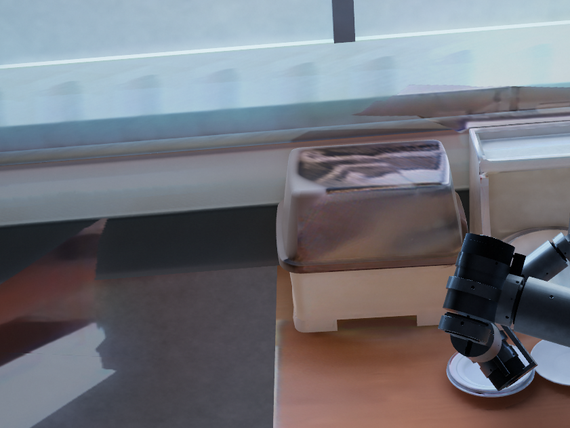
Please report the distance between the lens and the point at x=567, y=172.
3.35 m
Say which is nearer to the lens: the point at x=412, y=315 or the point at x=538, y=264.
The point at x=538, y=264
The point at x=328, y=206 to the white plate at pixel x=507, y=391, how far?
0.46 m
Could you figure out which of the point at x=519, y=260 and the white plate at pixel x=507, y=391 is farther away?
The white plate at pixel x=507, y=391
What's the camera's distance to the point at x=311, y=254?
3.14 m
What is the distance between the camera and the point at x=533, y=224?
3.41 m
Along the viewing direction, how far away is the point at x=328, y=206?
3.13 m
